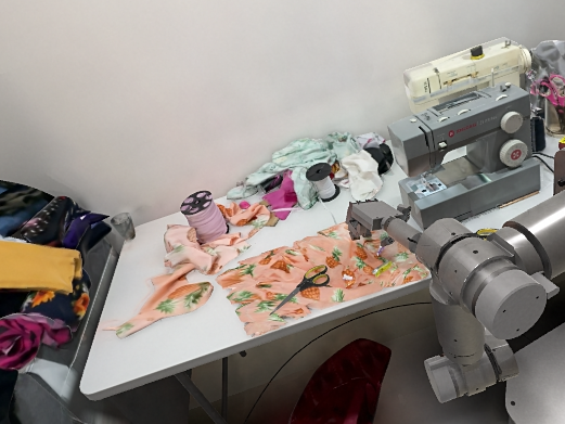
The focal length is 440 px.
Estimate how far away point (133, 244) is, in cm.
164.6
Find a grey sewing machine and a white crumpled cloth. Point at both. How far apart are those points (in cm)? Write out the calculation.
Grey sewing machine: at (497, 110), depth ~ 116.6 cm
White crumpled cloth: at (364, 165), depth ~ 152.7 cm
Offset in the image plane ~ 34.8 cm
Depth offset = 152.7 - 116.6 = 36.1 cm
Straight-line distance = sqrt(offset in the image plane**2 + depth offset**2) = sqrt(34.8**2 + 36.1**2) = 50.1 cm
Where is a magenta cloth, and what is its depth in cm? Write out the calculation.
Position in the image: (277, 197)
Opposite edges: (271, 210), (293, 183)
Apparent size = sqrt((293 - 271)**2 + (210 - 183)**2) = 35 px
Actual size ~ 12.4 cm
Distance = focal length * actual size / apparent size = 440 * 12.4 / 35 = 155.9 cm
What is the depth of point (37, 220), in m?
1.466
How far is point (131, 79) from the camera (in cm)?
144.8
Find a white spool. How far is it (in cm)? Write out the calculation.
Position in the image: (328, 191)
Opposite edges: (314, 163), (331, 200)
Apparent size = sqrt((331 - 314)**2 + (200 - 163)**2) = 41 px
Actual size ~ 14.1 cm
Distance = focal length * actual size / apparent size = 440 * 14.1 / 41 = 151.3 cm
